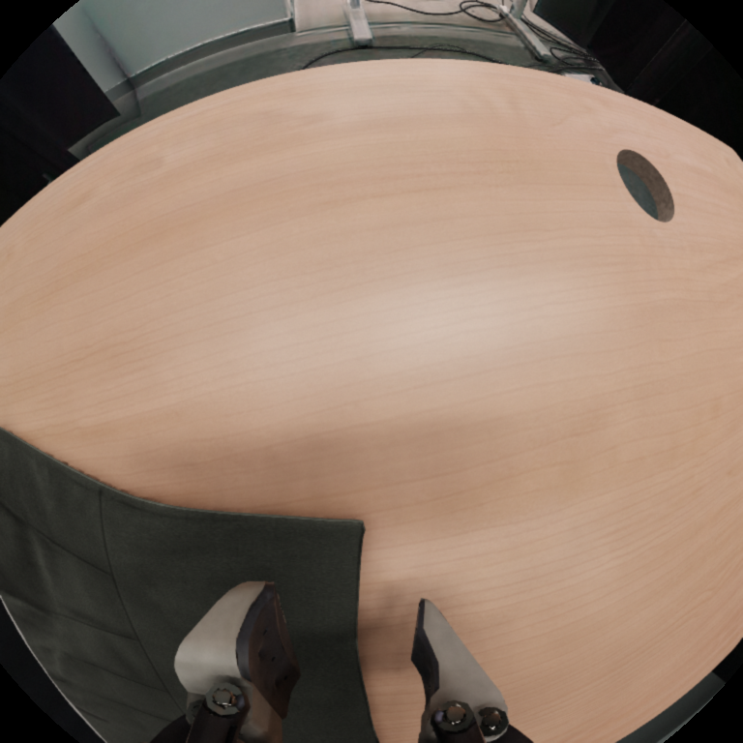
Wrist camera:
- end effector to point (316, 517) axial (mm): 21
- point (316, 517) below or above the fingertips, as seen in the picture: above
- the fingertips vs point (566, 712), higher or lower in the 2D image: higher
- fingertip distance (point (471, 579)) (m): 0.049
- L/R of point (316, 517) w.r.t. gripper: left
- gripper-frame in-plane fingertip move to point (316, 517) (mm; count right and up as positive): [-14, 22]
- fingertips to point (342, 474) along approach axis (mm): 26
